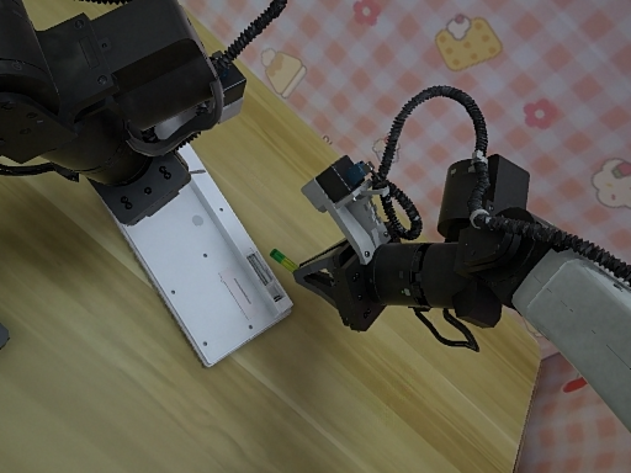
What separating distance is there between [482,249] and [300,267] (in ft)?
0.715

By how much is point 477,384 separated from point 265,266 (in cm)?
34.8

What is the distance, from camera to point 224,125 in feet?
2.266

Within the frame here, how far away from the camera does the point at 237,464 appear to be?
515mm

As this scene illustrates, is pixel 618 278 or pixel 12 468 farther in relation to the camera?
pixel 12 468

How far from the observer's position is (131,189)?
0.409m

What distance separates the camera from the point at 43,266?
501 mm

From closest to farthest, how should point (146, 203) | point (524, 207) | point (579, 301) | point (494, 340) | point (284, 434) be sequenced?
point (579, 301) → point (146, 203) → point (524, 207) → point (284, 434) → point (494, 340)

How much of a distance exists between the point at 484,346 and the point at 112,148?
0.604 metres

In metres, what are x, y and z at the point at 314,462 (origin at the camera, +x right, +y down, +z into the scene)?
(-0.001, 0.239, 0.557)

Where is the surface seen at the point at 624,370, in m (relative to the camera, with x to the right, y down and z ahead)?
(0.158, 0.069, 0.271)

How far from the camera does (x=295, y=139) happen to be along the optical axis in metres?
0.745

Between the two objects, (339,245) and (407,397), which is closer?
(339,245)

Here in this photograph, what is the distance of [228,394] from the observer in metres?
0.541

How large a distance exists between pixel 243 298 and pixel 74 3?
16.62 inches

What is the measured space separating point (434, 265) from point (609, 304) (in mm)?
156

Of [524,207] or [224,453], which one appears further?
[224,453]

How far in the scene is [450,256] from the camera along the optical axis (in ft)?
1.406

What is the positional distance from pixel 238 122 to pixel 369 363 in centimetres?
35.6

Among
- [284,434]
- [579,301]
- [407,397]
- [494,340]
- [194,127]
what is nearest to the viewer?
[579,301]

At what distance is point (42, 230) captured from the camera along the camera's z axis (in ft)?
1.688

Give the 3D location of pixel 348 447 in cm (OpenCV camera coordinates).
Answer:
(3.6, 23.4, 58.5)

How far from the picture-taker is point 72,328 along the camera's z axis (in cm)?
49.1
